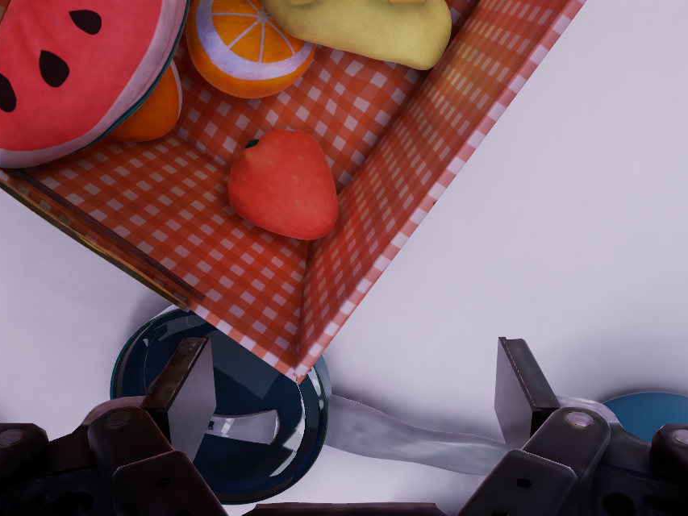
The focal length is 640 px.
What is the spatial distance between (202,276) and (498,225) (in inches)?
5.76

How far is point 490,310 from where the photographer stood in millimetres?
326

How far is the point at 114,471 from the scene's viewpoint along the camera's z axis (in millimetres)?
111

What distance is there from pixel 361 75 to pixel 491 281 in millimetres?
119

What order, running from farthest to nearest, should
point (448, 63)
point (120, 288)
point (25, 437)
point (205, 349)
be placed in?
point (120, 288), point (448, 63), point (205, 349), point (25, 437)

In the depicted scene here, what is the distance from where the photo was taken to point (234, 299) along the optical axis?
25.2 cm

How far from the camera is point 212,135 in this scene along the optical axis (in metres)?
0.315

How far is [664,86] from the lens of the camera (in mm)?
286

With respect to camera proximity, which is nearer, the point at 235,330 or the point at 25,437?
the point at 25,437

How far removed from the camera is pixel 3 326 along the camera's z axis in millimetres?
370

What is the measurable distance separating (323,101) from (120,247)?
11.8cm

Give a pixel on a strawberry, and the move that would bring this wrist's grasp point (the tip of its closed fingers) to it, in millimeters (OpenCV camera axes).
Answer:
[280,190], offset (-29, -54, 84)

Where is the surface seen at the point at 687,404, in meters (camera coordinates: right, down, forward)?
(0.166, 0.071, 0.305)

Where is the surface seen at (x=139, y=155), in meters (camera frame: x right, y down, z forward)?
(-0.090, -0.045, 0.288)

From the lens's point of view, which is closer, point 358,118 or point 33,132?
point 33,132

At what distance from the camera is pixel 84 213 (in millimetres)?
241

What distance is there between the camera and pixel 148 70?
0.229m

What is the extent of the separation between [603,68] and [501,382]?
0.189 metres
